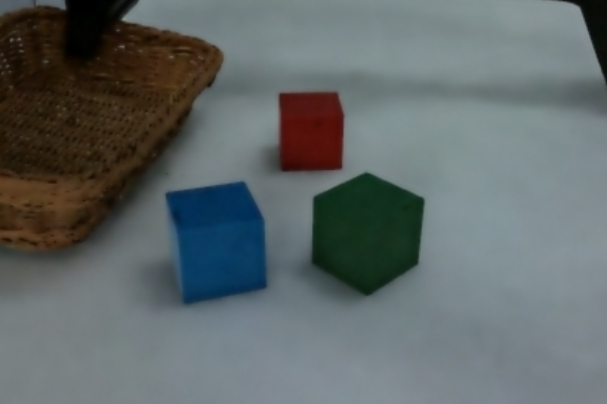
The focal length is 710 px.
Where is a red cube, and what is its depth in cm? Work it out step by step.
Location: (299, 138)
Edge pixels: (310, 91), (310, 170)
Span in the image = 170 - 91 = 79 px
True span ~ 6.7 cm
Depth = focal length * true span / span in the image = 710 * 6.7 / 79 = 60.2 cm
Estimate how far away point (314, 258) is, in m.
0.45
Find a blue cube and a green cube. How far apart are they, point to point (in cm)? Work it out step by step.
Blue cube: at (210, 255), depth ~ 40.8 cm
Green cube: at (348, 246), depth ~ 42.8 cm
Offset in the image plane ~ 7.9 cm
Depth offset = 42.8 - 40.8 = 2.0 cm
Total distance = sqrt(offset in the image plane**2 + depth offset**2) = sqrt(7.9**2 + 2.0**2) = 8.1 cm
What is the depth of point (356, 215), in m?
0.42
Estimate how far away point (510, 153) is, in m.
0.62
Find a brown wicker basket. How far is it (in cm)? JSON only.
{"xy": [74, 197], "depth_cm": 40.6}
